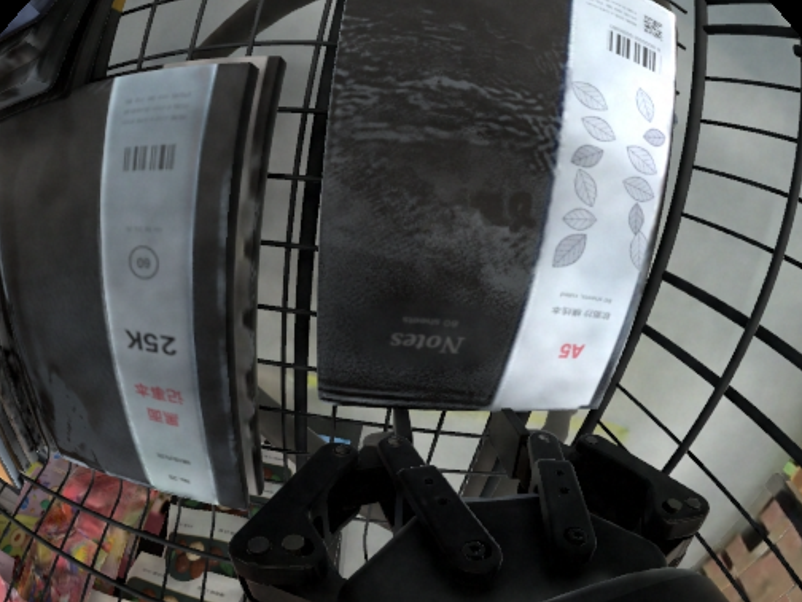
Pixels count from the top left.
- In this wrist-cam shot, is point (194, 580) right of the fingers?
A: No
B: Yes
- A
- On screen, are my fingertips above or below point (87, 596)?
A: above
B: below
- A
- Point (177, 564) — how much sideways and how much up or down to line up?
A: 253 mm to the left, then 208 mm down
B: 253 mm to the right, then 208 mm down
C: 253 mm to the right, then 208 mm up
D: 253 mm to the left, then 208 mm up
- A
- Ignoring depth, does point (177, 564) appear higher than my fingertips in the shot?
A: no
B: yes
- A
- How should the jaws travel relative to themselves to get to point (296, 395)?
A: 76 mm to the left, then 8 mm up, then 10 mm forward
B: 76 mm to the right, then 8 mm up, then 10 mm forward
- A
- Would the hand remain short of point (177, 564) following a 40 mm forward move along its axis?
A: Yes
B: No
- A
